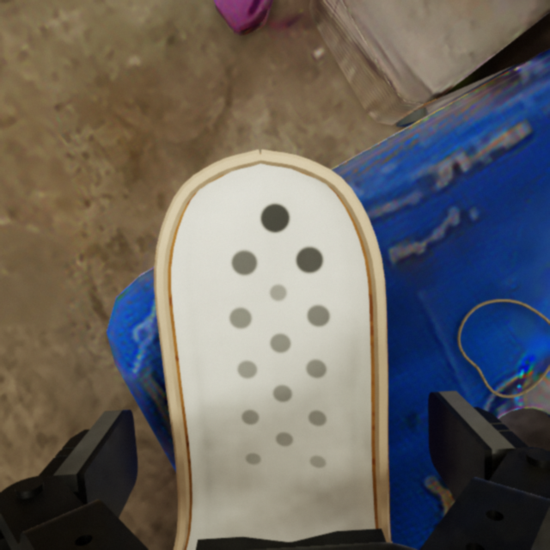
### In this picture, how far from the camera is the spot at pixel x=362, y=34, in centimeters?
That's 29.0 centimeters.

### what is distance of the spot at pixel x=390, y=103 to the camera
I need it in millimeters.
Around 316 millimeters.

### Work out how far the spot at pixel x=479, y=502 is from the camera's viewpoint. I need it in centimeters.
Around 7.7 centimeters.

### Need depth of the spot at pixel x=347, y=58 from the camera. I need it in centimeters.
It's about 33.6 centimeters away.

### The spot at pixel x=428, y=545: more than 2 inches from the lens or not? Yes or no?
Yes

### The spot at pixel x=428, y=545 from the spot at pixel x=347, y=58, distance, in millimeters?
Roughly 327 millimeters.

